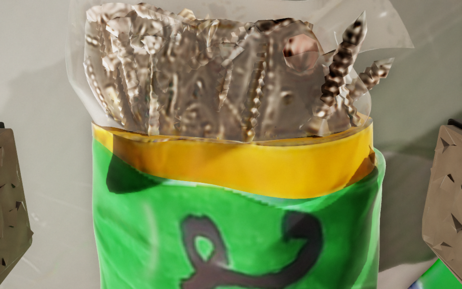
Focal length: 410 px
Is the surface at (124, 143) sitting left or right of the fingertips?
left
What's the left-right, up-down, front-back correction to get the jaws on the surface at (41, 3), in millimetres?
50 mm left, 34 mm up and 46 mm forward
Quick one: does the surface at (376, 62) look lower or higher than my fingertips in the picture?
higher
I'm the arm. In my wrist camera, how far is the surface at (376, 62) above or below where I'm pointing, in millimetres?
23 mm up
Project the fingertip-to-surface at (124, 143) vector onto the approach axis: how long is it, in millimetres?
7 mm
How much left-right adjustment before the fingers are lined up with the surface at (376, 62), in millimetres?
30 mm right
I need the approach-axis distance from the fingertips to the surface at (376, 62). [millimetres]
9 mm
